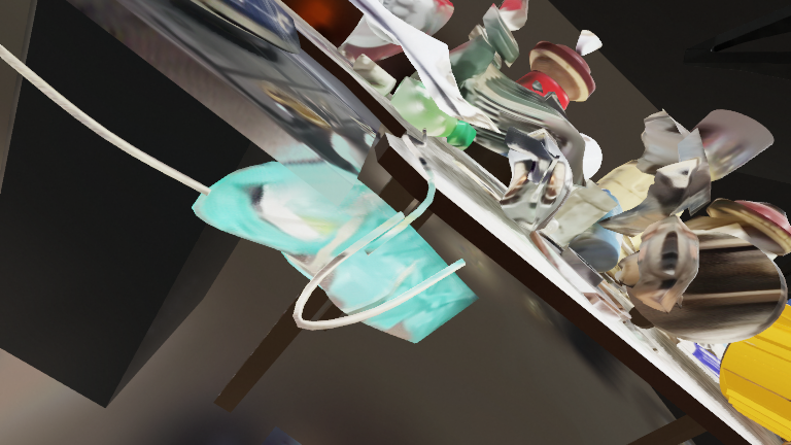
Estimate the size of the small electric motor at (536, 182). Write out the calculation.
Actual size: about 10.5 cm
Edges: (533, 230), (540, 128)
Apparent size = sqrt((540 - 533)^2 + (230 - 128)^2) = 102 px
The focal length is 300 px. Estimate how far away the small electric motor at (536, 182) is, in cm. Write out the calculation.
Distance = focal length * actual size / apparent size = 300 * 10.5 / 102 = 30.9 cm
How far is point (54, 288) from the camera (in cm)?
46.7
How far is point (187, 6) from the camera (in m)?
0.267
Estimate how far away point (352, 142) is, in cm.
28.2
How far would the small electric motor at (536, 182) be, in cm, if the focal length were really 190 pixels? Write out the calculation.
Distance = focal length * actual size / apparent size = 190 * 10.5 / 102 = 19.6 cm
